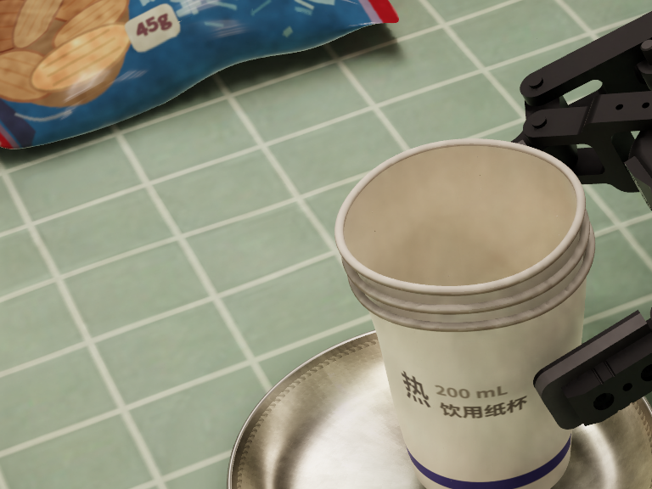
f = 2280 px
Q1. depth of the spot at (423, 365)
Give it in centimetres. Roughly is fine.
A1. around 67 cm

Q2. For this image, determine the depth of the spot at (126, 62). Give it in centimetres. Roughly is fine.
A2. around 90 cm

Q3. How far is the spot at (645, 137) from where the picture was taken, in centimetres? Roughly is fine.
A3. around 71 cm

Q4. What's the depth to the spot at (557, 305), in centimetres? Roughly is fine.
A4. around 66 cm

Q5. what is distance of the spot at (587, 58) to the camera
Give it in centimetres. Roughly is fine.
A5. around 74 cm

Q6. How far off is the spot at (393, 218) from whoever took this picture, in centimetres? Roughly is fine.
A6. around 70 cm

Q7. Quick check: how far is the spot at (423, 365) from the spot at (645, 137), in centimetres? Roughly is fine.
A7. around 10 cm

